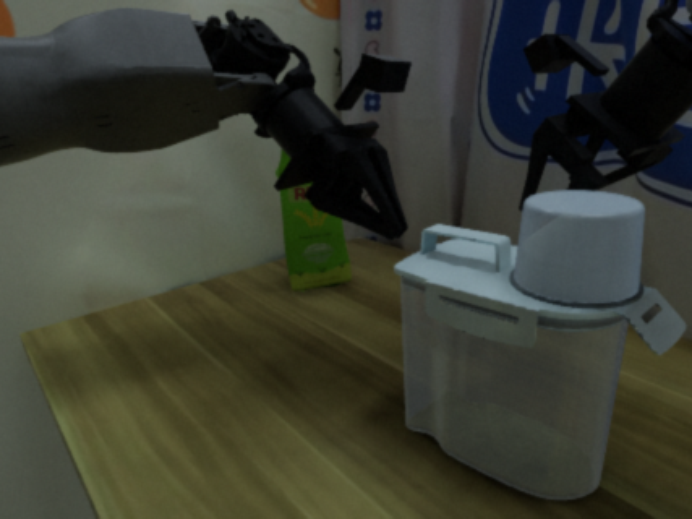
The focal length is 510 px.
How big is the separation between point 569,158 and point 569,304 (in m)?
0.132

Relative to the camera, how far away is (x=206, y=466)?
16.84 inches

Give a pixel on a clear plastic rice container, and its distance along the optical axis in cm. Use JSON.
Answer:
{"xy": [564, 401], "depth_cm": 34.7}

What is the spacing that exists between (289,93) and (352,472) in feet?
1.075

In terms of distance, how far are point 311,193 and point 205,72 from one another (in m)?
0.135

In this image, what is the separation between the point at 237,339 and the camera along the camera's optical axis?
636 millimetres

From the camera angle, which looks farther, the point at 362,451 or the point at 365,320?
the point at 365,320

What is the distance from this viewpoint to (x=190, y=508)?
0.386 meters

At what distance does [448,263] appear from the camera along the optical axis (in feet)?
1.348

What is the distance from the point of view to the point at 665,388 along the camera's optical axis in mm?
506

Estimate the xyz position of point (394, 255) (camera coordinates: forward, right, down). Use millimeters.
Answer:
(911, 86, -7)

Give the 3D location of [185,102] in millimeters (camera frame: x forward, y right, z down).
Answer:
(442, -139, -135)

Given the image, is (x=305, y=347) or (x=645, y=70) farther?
(x=305, y=347)

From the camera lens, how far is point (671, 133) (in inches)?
16.89

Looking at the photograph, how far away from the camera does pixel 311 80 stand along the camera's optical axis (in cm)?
46.7

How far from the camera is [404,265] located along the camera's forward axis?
41.2 cm

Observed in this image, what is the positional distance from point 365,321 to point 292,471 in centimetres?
27.5

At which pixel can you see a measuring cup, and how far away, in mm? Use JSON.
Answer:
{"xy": [564, 247], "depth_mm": 320}

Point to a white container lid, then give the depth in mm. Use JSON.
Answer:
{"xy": [461, 278], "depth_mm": 380}

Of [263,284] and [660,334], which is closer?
[660,334]
